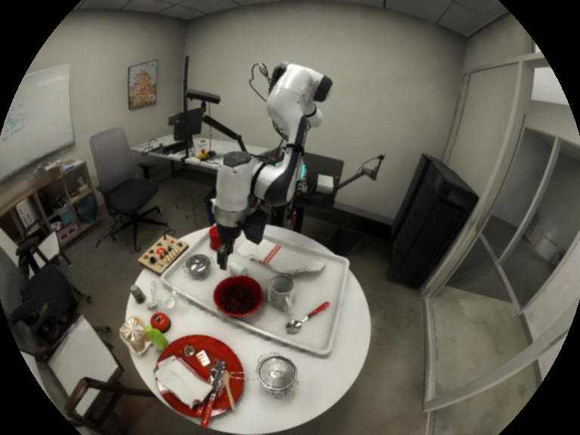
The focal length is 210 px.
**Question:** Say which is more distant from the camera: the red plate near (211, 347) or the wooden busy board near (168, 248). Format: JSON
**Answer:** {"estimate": "wooden busy board"}

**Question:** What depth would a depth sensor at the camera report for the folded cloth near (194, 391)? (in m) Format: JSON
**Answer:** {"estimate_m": 0.353}

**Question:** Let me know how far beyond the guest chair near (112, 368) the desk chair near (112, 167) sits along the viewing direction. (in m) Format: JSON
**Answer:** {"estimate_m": 0.975}

